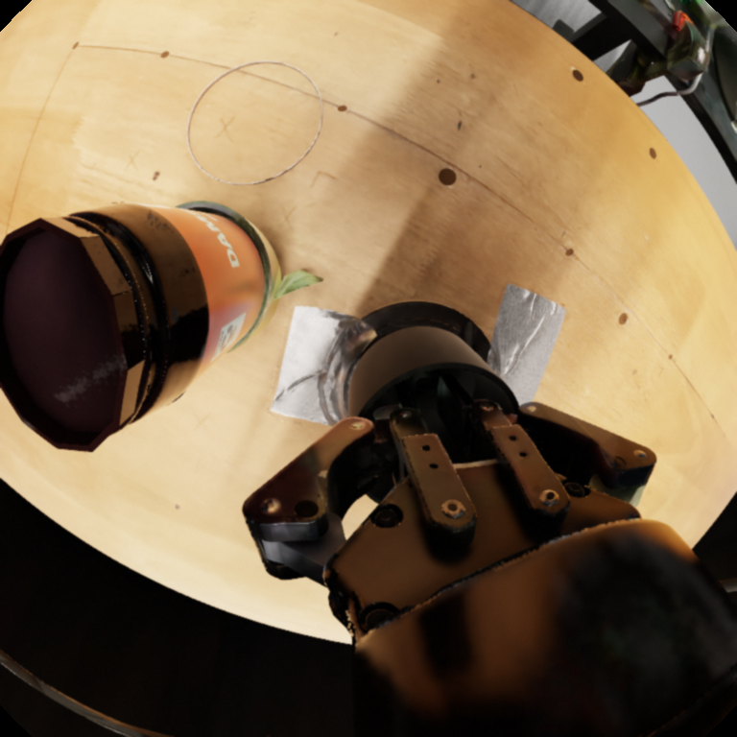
* **viewer distance to the jar @ [101, 332]:** 6.4 cm
* **greater camera distance (the point at [30, 416], the point at [164, 56]):** The point at [164, 56]
* **the point at [173, 146] depth:** 14.8 cm
* **the point at [251, 666] camera distance:** 39.5 cm
* **distance from the jar @ [101, 332] to the point at [251, 666]:** 61.5 cm
